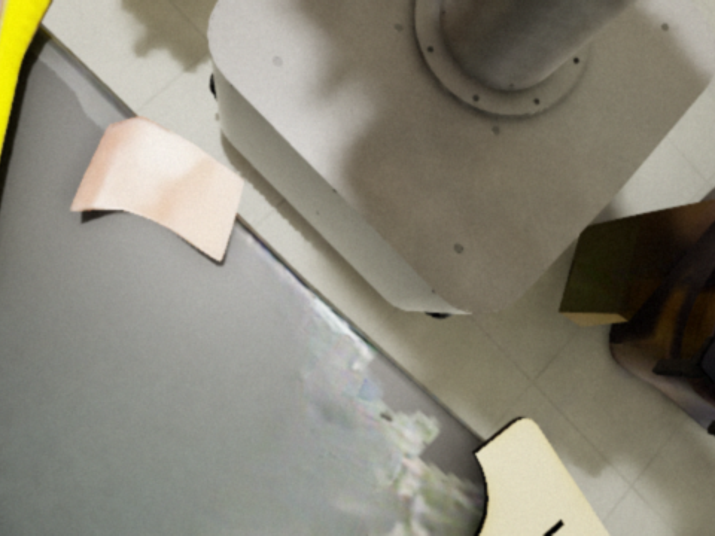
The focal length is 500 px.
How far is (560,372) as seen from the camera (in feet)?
3.410

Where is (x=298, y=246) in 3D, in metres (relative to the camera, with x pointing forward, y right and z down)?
(0.940, -0.112, -0.041)

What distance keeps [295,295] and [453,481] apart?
0.286ft

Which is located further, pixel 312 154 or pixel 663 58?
pixel 663 58

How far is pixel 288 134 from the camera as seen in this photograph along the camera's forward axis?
62.3 centimetres

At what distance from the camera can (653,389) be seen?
1083 millimetres

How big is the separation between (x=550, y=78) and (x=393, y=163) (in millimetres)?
251

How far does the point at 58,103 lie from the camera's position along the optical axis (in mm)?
161

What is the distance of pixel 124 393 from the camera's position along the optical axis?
0.159 meters

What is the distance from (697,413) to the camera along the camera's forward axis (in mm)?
1032

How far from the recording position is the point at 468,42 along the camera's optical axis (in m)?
0.627

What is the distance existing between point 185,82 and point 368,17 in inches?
16.64

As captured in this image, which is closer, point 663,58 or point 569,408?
point 663,58

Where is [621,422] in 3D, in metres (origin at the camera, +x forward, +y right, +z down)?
(1.062, 0.538, 0.315)

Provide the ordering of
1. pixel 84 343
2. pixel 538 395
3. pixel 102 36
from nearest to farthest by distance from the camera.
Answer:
pixel 84 343 < pixel 102 36 < pixel 538 395

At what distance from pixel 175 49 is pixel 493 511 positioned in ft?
3.169

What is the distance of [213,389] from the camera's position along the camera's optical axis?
0.165 metres

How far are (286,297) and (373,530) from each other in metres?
0.086

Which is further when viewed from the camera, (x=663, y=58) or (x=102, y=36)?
(x=102, y=36)

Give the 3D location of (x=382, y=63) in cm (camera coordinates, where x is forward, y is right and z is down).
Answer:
(65.7, 3.1, -26.7)

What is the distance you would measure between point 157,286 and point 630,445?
3.774 ft

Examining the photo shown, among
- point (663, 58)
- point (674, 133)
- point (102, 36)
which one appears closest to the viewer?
point (663, 58)

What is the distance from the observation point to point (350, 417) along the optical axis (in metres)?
0.175
